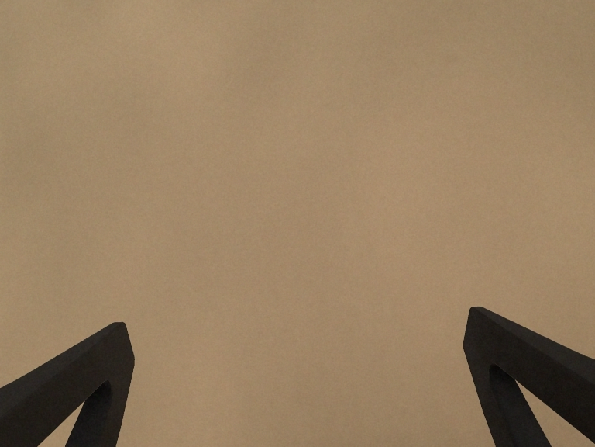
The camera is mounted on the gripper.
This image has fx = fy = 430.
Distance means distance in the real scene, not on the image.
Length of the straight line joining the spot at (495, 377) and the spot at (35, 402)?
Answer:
9.6 cm
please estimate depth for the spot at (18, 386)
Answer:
It's 7.6 cm away.
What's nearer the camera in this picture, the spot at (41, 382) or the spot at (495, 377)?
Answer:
The spot at (41, 382) is nearer.
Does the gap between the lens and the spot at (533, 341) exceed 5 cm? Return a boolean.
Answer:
true
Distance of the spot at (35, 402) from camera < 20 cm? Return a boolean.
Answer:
true
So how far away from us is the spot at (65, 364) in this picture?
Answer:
Around 8.5 cm.
